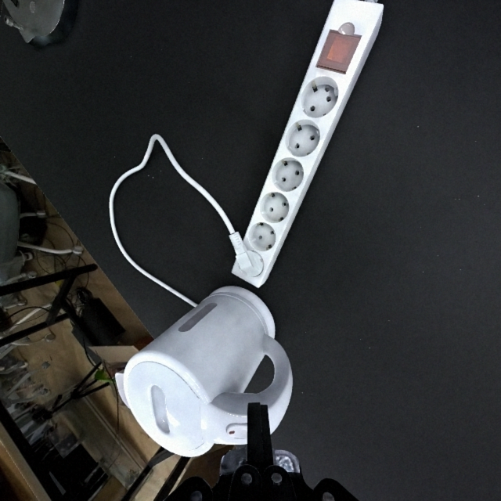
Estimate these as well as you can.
how far is the white power strip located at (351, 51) off the gripper centerline, left or right? right: 9.6 cm
The white power cord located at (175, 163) is the target. How far do I shift sideways and vertically to align? left: 10.3 cm, up: 20.4 cm
In this image, is the white electric kettle located at (186, 387) less than 25 cm from the tips of the fingers? Answer yes or no. yes
Move the end effector until it points at point (351, 216) — how far in each direction, sideways and vertical? right: 12.6 cm, up: 13.4 cm
Along the approach direction, how far is the white power strip past the fingertips? about 10.5 cm
For alignment with point (136, 247), what lateral step should the arm take? left: 23.5 cm
